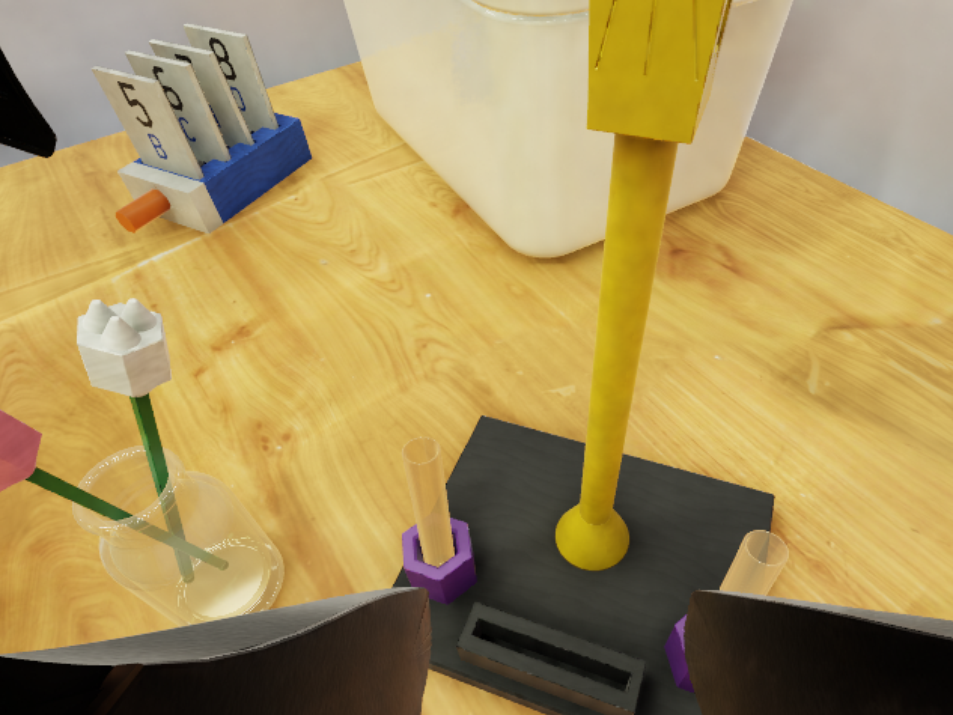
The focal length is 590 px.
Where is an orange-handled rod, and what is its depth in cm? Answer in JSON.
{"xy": [125, 216], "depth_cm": 39.8}
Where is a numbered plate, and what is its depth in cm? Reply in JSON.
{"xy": [151, 145], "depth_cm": 40.8}
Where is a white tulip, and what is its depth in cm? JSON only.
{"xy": [139, 360], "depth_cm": 15.7}
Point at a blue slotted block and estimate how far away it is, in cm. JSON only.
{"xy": [235, 194], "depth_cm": 43.4}
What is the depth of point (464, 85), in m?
0.337
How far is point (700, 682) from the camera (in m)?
0.091
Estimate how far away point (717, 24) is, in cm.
9.3
